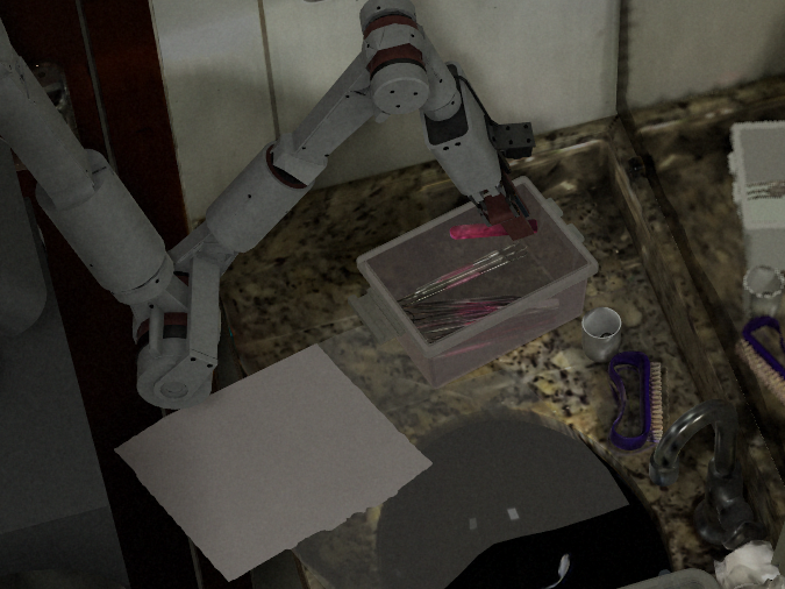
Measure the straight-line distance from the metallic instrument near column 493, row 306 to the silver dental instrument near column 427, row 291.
roughly 0.07 metres
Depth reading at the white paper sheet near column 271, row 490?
roughly 2.37 metres
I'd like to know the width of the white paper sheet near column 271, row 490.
roughly 0.22 metres
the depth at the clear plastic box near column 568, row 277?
roughly 2.40 metres
